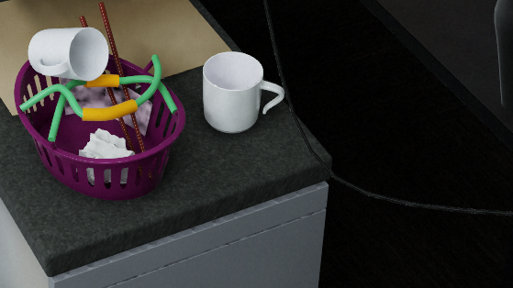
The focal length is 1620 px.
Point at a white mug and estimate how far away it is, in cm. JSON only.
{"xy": [229, 103], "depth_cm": 196.4}
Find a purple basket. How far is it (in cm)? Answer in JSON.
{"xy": [63, 145], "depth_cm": 199.3}
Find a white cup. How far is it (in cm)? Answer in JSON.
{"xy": [76, 52], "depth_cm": 197.8}
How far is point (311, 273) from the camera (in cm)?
207.5
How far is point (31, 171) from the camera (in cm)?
196.1
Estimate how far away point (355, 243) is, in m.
2.615
